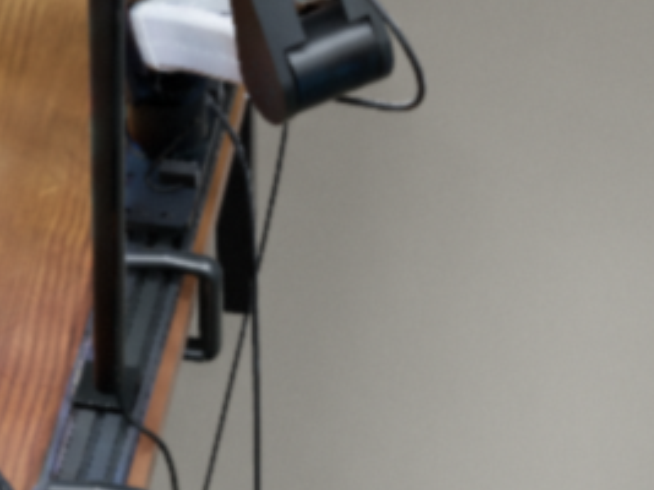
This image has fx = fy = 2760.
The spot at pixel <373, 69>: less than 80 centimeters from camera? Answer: nope
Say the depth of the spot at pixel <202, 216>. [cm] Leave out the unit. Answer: 220
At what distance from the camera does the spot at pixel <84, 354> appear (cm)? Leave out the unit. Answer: 207
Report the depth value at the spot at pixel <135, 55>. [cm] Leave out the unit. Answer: 212
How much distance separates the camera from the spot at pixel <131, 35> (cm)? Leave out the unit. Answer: 211
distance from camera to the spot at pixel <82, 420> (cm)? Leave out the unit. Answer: 203
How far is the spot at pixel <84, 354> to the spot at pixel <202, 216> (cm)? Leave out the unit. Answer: 19
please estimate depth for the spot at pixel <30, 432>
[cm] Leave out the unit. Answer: 205
